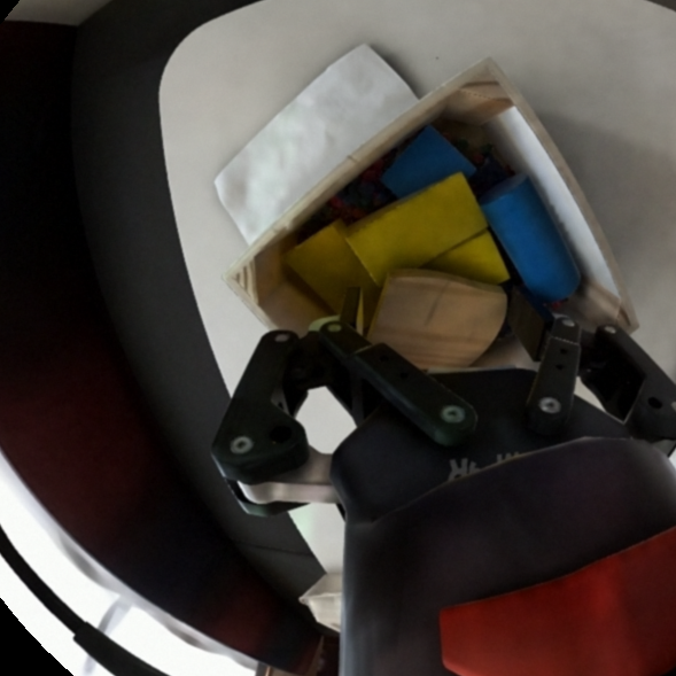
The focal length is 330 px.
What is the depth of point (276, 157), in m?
0.161
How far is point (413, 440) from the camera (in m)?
0.074
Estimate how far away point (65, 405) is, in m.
0.397
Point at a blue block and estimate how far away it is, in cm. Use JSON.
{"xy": [422, 153], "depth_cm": 13.5}
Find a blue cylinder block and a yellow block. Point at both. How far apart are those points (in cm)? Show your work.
Blue cylinder block: at (527, 207), depth ≈ 12.8 cm
Yellow block: at (371, 239), depth ≈ 14.5 cm
Gap in the image plane ≈ 6.9 cm
Depth gap = 14.5 - 12.8 = 1.7 cm
Total distance = sqrt(gap in the image plane^2 + depth gap^2) = sqrt(6.9^2 + 1.7^2) = 7.1 cm
